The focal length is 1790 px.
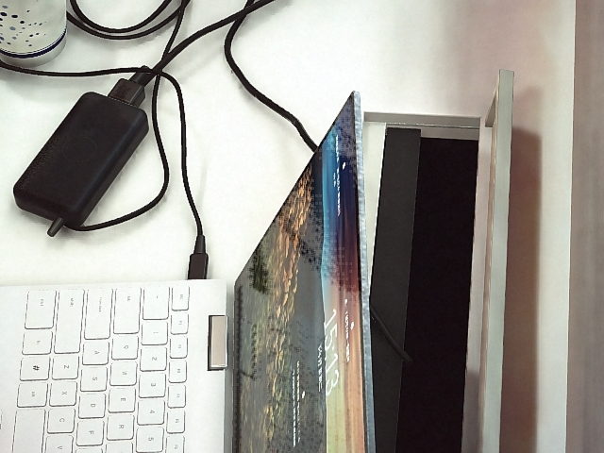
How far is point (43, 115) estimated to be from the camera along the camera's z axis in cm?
123.5

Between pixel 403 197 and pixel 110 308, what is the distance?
0.215 m

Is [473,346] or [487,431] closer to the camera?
[487,431]

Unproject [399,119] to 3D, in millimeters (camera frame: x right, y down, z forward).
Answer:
(67, -74, 1232)

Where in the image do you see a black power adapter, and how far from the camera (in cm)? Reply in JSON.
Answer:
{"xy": [90, 139], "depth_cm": 119.3}

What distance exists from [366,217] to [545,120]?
0.144 m

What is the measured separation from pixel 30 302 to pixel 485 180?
1.016 feet

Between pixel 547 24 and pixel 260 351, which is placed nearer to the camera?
pixel 260 351

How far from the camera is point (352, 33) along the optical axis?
127.4 centimetres

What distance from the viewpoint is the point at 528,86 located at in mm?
1238

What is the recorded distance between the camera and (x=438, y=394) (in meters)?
1.247

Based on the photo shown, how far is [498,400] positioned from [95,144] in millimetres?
339

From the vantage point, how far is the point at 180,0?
4.263 ft

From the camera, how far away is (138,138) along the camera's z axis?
3.951 ft

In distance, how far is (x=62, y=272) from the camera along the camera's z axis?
1152 millimetres

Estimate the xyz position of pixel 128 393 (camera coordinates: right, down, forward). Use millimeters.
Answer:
(-105, 101, 1081)

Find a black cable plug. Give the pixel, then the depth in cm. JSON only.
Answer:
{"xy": [201, 270], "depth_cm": 113.8}

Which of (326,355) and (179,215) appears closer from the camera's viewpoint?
(326,355)

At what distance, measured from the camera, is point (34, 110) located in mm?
1238
